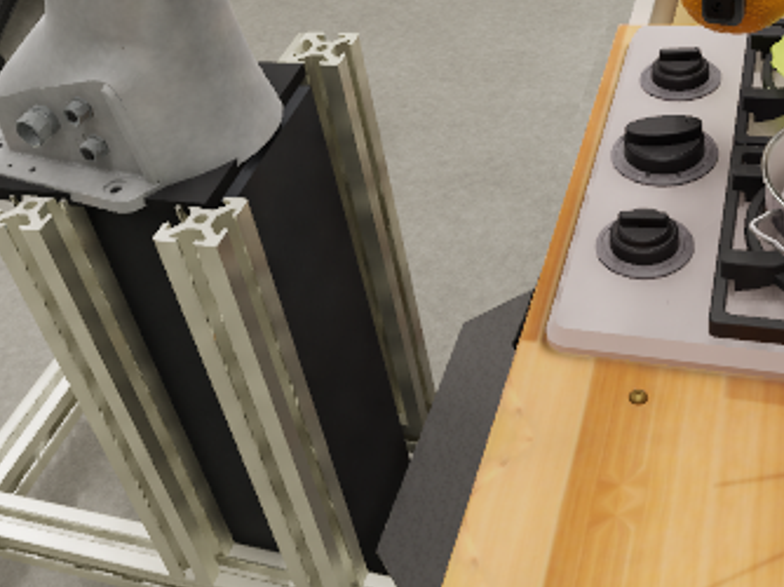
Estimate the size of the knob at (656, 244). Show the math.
True size: about 5.2 cm
Opposite edges: (596, 244), (694, 244)
Size in pixels = 694 - 596 = 98 px
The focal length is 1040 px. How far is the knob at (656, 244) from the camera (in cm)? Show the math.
Depth = focal length * true size / size in pixels = 1040 * 5.2 / 98 = 55.2 cm
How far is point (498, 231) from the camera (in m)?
1.506
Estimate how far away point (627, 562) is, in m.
0.440
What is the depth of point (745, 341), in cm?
50.8
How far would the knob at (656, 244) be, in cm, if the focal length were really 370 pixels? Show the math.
Depth = focal length * true size / size in pixels = 370 * 5.2 / 98 = 19.6 cm
